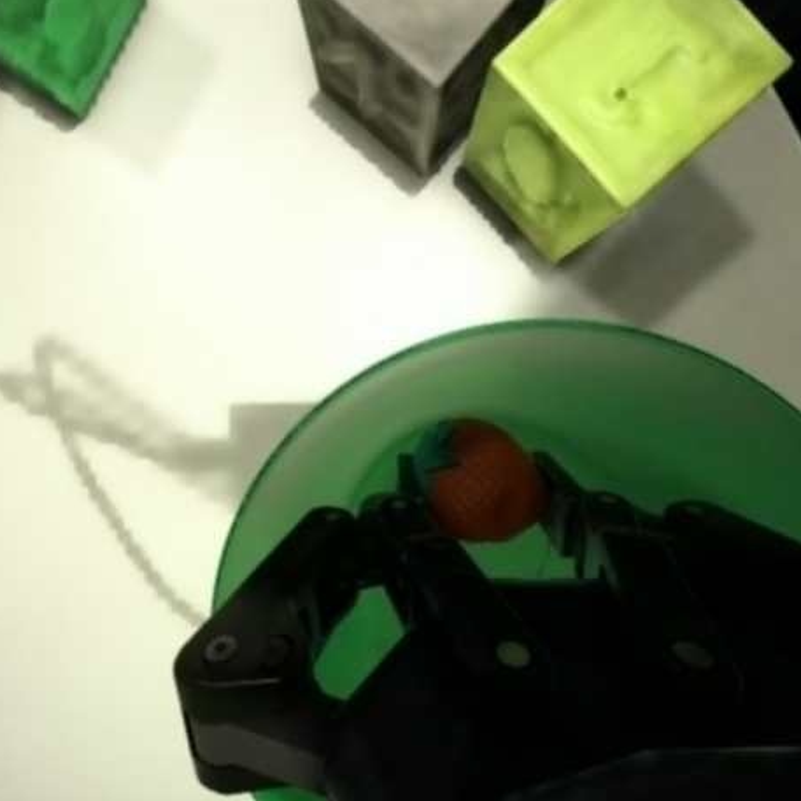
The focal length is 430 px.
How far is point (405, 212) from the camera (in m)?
0.171
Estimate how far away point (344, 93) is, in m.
0.159
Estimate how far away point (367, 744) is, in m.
0.061
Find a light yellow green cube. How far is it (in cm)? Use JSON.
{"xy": [545, 118], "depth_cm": 11.4}
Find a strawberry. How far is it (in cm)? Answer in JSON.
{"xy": [451, 472], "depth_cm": 13.5}
